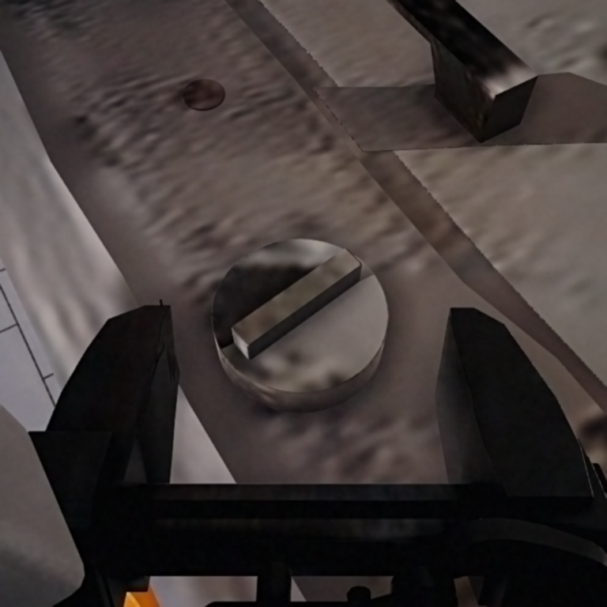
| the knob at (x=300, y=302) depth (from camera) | 0.154 m. |
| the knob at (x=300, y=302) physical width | 0.042 m. |
